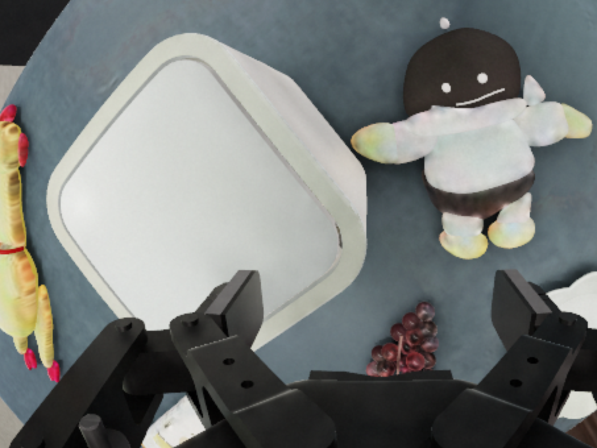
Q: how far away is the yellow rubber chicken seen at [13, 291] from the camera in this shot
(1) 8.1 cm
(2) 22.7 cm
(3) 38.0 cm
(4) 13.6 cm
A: 3
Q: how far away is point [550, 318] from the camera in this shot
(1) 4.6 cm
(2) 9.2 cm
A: 2
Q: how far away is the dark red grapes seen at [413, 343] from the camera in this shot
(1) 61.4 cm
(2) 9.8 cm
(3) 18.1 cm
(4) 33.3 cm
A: 4
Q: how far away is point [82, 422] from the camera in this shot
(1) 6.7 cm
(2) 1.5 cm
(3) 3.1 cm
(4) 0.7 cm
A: 1
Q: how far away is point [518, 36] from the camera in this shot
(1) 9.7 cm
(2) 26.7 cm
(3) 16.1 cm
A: 2
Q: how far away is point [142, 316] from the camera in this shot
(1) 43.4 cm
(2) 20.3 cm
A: 2
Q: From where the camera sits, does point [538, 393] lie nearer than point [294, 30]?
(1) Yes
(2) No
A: 1
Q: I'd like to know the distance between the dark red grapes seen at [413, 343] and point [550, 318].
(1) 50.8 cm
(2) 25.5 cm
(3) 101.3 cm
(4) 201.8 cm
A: 2
